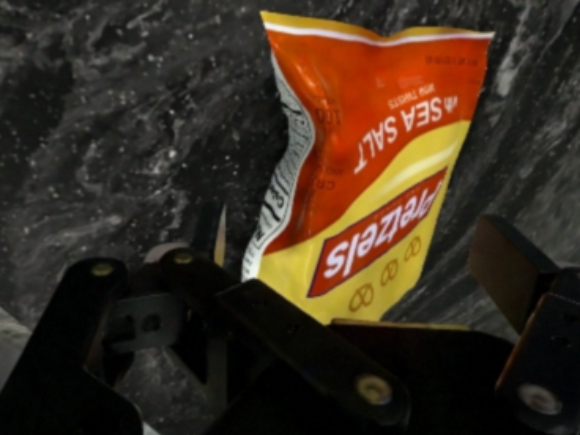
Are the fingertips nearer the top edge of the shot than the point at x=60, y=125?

no

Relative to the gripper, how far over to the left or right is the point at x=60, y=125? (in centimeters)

left 10.7 cm

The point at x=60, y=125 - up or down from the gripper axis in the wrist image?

up

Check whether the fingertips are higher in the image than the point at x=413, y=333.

yes

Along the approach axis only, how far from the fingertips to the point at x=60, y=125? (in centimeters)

approximately 1.3 cm

